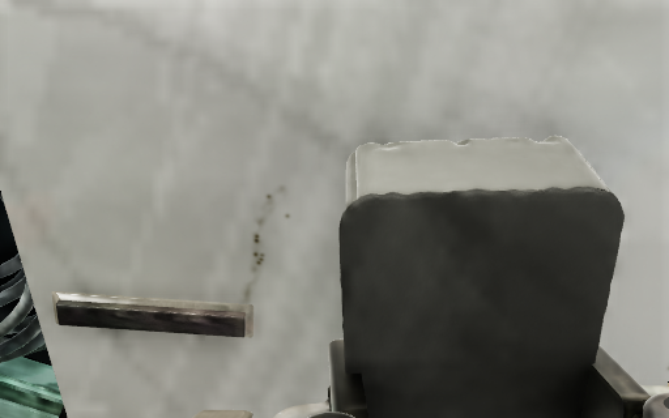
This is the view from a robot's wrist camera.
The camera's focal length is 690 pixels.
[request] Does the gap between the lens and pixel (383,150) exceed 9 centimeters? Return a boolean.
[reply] True
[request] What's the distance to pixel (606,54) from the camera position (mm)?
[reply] Approximately 173 millimeters
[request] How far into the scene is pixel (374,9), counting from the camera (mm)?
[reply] Approximately 170 millimeters
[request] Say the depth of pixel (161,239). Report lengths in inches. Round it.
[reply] Approximately 8 inches
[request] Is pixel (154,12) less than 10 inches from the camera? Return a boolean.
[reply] True
